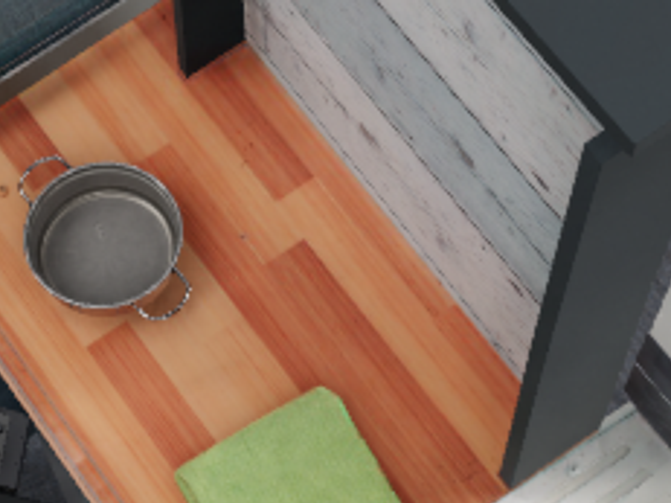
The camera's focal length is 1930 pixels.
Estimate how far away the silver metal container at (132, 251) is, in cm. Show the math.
Actual size ~ 10.0 cm
Edges: (23, 232), (182, 246)
Apparent size = sqrt((182 - 23)**2 + (246 - 232)**2) = 160 px
Depth = focal length * actual size / apparent size = 1930 * 10.0 / 160 = 120.6 cm
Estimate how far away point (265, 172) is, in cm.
123.0
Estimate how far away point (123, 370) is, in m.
1.194
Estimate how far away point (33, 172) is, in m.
1.246
